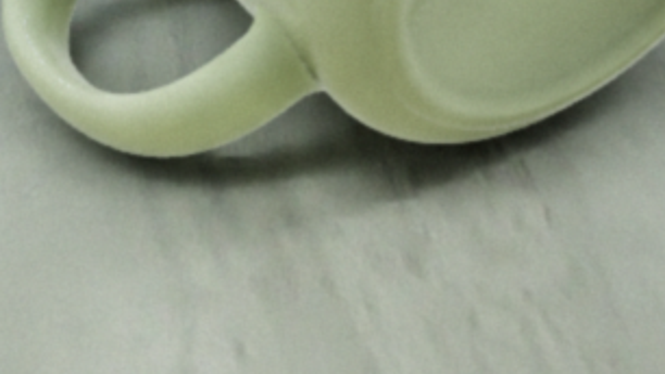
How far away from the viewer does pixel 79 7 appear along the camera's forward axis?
0.209 meters

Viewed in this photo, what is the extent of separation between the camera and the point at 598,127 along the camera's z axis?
188mm

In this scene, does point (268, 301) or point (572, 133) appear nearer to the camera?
point (268, 301)

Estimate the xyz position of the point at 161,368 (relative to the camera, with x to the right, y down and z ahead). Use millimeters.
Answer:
(-23, 24, 151)

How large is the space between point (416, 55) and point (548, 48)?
27 millimetres

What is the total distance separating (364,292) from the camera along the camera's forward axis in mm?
161

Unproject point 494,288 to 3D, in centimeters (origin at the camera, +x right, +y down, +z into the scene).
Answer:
(2.3, 1.4, 16.2)

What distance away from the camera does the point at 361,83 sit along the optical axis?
5.95 inches

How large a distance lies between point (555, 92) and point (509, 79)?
0.010 meters

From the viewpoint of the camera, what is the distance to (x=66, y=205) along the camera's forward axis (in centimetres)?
17.2

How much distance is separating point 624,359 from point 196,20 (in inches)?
3.91

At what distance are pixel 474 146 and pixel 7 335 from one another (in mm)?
79

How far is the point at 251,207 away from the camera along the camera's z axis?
173mm

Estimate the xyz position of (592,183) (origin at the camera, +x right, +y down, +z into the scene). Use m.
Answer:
(0.041, -0.001, 0.178)

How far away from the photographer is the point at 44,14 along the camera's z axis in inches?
7.35

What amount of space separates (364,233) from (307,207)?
10 mm

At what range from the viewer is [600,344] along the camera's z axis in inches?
6.11

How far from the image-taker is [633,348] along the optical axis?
0.155 meters

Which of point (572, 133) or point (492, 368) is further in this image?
point (572, 133)

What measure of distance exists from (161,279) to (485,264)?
0.155ft
